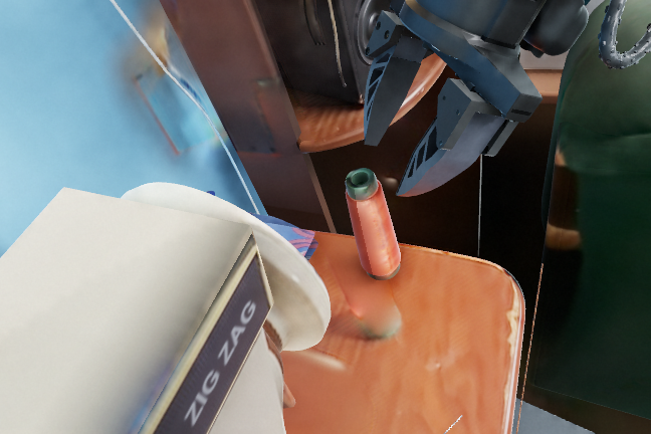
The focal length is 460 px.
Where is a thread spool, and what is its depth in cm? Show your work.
Position in the image: (360, 201)
Opposite edges: (352, 229), (390, 219)
Span in pixels = sqrt((390 - 352)^2 + (229 - 219)^2) = 39 px
True span: about 3.0 cm
Distance from the camera = focal length * true span / span in pixels = 460 * 3.0 / 39 = 35.4 cm
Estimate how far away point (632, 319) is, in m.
0.661
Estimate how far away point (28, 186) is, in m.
0.560
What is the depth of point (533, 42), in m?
0.282
